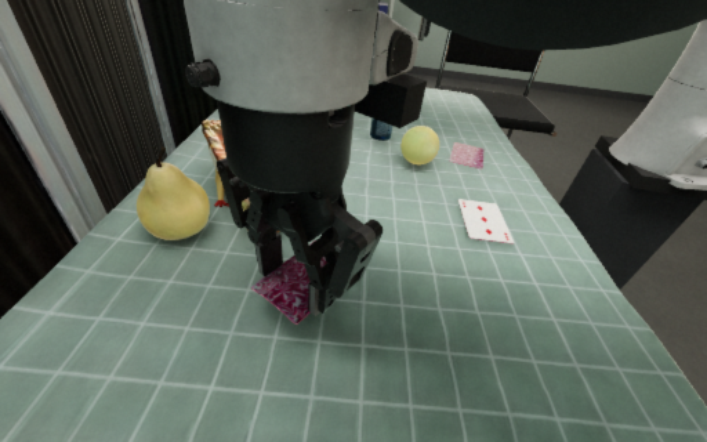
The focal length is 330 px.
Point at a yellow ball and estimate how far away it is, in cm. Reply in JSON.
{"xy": [413, 141], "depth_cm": 51.4}
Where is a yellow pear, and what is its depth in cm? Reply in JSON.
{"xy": [163, 203], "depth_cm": 32.4}
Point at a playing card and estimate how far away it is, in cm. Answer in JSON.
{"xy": [493, 227], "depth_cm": 43.3}
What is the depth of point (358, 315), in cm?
31.0
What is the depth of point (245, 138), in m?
0.162
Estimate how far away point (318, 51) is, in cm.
13.2
